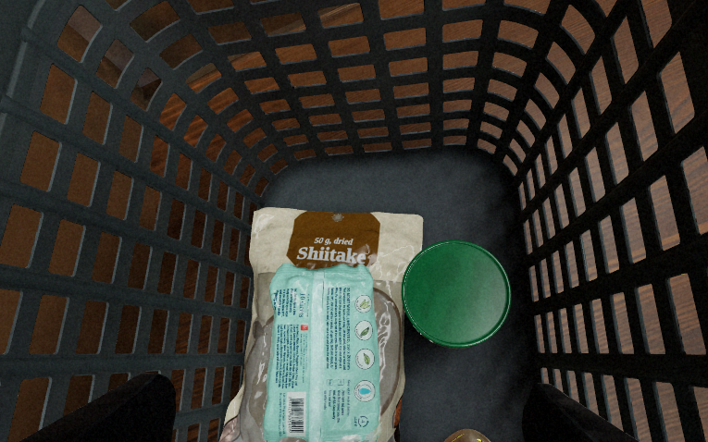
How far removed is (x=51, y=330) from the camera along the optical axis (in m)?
0.283

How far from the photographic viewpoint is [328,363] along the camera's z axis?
28.4 centimetres

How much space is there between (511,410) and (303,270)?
186 mm

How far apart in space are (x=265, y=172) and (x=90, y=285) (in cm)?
18.5

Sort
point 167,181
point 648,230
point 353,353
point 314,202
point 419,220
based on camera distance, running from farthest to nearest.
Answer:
1. point 314,202
2. point 419,220
3. point 353,353
4. point 167,181
5. point 648,230

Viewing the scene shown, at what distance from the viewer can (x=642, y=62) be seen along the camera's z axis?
0.504ft

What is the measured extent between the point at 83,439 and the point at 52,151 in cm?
35.8

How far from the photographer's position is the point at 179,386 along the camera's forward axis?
38.3 cm

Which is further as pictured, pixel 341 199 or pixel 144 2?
pixel 341 199

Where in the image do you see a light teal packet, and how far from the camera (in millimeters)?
(330, 317), 288 millimeters

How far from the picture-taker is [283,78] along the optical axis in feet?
0.920

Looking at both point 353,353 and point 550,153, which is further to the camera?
point 550,153

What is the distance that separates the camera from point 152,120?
9.96 inches

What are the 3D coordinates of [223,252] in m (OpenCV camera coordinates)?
(-0.102, 0.025, 0.314)

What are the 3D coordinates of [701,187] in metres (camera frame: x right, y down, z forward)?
(0.296, -0.028, 0.340)

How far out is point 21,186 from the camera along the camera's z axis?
6.97 inches

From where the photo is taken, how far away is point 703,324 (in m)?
0.124

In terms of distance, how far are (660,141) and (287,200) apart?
11.83 inches
